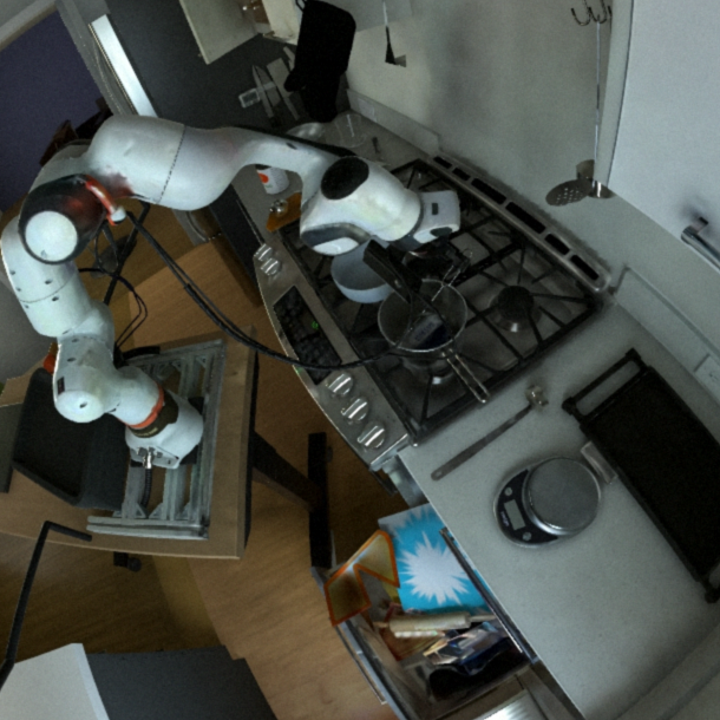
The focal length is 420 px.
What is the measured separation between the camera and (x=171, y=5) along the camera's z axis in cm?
98.3

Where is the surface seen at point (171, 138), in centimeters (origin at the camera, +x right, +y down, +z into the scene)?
(-22.8, -25.9, 41.1)

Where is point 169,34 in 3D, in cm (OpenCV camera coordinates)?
(-71.3, -116.0, 106.7)

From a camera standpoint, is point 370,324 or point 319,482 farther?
point 319,482

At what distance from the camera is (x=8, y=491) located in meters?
0.990

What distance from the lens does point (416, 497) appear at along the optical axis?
116.4 centimetres

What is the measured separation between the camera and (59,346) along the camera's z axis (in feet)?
1.996

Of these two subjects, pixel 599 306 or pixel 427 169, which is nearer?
pixel 599 306

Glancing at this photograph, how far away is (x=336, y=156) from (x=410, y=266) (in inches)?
19.30

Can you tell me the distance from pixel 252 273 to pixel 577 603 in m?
2.017

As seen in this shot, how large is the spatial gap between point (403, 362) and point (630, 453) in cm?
48.7

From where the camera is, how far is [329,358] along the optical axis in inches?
36.86

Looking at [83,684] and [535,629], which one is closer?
[535,629]

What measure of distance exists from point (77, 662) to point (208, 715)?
0.528 metres

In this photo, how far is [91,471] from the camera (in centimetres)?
75.0

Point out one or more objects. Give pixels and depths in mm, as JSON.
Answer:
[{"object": "black oven mitt", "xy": [319, 76], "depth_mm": 857}, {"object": "cabinet door", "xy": [210, 20], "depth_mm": 994}, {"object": "black griddle tray", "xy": [708, 522], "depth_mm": 539}, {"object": "silver kitchen scale", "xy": [563, 512], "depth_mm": 630}]

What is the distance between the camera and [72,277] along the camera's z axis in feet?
1.675

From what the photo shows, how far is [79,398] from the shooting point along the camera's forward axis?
56.4cm
